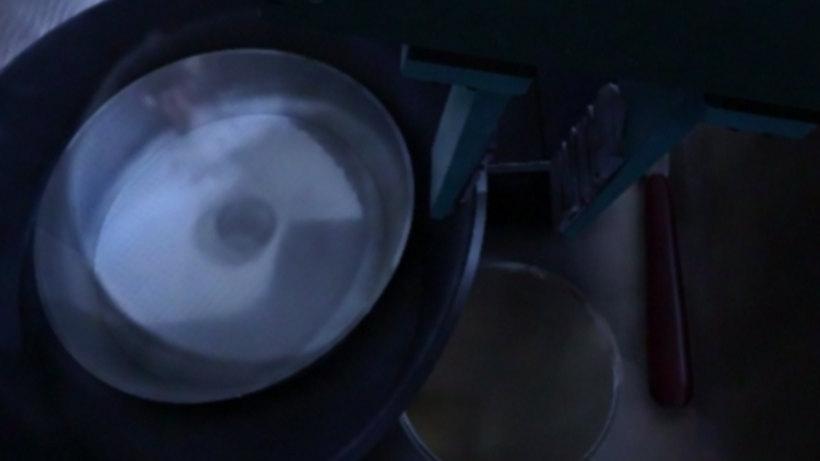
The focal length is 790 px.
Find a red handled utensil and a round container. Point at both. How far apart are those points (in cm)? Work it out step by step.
Red handled utensil: pixel (672, 362), depth ≈ 31.2 cm
Round container: pixel (216, 168), depth ≈ 32.6 cm
Offset across the image ≈ 19.9 cm
Depth offset = 32.6 − 31.2 = 1.4 cm
Distance = √(offset across the image² + depth offset²) = √(19.9² + 1.4²) = 19.9 cm
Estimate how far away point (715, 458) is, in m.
0.29
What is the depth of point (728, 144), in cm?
32.8
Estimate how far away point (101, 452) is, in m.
0.27
